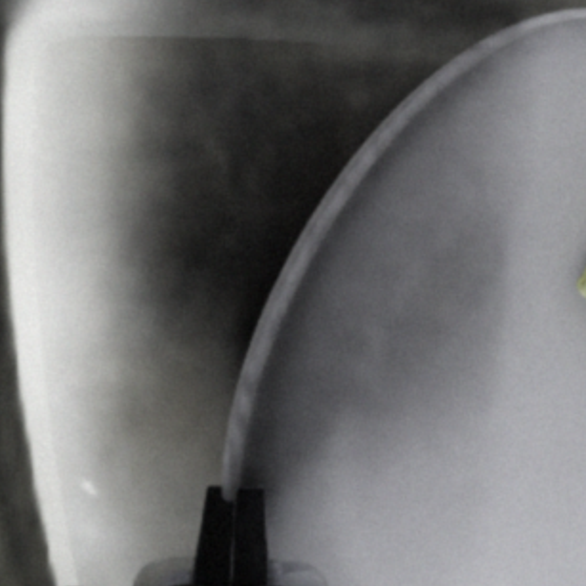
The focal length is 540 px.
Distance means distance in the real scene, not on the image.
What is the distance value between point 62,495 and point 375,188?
154 millimetres

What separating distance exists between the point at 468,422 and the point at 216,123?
12.2cm

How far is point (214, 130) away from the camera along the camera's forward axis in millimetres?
160

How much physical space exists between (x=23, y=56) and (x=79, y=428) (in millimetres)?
125

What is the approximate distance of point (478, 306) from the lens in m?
0.148

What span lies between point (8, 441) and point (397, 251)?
0.472 ft

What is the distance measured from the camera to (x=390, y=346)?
0.463 feet

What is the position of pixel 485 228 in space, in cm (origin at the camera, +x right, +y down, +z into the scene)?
(5.4, -1.6, 14.3)

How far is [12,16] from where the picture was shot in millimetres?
131

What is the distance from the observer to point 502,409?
16.2cm

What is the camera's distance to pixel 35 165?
0.483 feet

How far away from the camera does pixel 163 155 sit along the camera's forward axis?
158 mm

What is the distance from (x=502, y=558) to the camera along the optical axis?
185 millimetres

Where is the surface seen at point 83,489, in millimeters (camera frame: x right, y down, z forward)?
(-74, 75, 179)

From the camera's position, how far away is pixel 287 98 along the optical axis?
163mm

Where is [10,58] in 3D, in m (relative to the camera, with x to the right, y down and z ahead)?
(-0.087, -0.068, 0.135)
